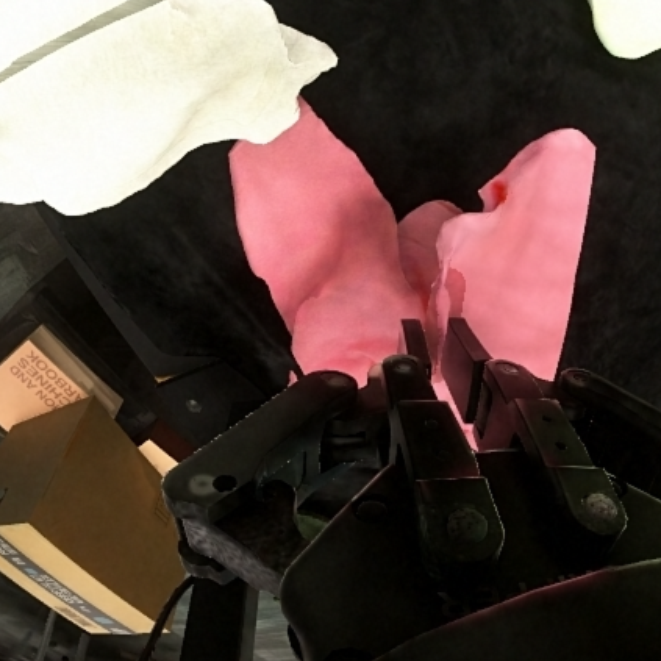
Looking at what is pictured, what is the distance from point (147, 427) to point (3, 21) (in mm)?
769

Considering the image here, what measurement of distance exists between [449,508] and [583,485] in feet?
0.097

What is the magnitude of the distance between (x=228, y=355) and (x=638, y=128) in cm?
23.3

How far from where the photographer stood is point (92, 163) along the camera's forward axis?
15.0cm

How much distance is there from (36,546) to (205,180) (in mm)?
584

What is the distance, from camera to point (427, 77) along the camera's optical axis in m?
0.175

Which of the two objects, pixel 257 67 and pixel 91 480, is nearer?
pixel 257 67

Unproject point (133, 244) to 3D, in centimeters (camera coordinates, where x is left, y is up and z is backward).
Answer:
(9.2, 4.0, -20.9)

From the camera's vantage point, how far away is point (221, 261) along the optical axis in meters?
0.219

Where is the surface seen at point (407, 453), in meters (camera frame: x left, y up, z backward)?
(-0.014, -0.023, -0.086)

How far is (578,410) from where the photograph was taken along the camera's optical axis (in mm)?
117

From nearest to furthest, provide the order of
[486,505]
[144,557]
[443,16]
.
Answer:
[486,505], [443,16], [144,557]

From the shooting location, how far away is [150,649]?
125mm

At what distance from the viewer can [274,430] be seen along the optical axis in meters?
0.103

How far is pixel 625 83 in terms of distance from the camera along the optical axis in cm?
17.1

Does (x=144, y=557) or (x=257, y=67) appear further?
(x=144, y=557)

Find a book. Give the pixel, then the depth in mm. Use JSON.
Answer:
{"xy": [50, 385], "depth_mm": 700}

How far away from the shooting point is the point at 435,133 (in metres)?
0.189
